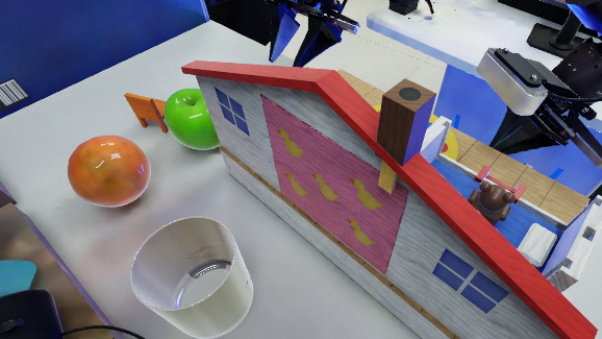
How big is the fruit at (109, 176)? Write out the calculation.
Real span ~ 7.7 cm
Edges: (109, 135), (109, 206)
Span in the image = 206 - 135 = 71 px
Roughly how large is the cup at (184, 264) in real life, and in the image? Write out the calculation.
Real span ~ 10.8 cm
Edges: (147, 238), (248, 309)
Span in the image = sqrt((248 - 147)**2 + (309 - 238)**2) = 123 px
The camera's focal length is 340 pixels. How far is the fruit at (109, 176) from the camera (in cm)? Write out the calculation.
Distance = focal length * real span / span in the image = 340 * 7.7 / 71 = 36.9 cm
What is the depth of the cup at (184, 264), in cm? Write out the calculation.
Distance = focal length * real span / span in the image = 340 * 10.8 / 123 = 29.9 cm
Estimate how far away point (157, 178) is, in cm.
42.3
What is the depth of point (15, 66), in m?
0.477
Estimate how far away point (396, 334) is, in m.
0.309
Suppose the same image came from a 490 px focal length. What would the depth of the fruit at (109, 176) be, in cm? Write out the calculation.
Distance = focal length * real span / span in the image = 490 * 7.7 / 71 = 53.1 cm
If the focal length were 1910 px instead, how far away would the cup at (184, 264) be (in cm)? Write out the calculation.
Distance = focal length * real span / span in the image = 1910 * 10.8 / 123 = 167.7 cm
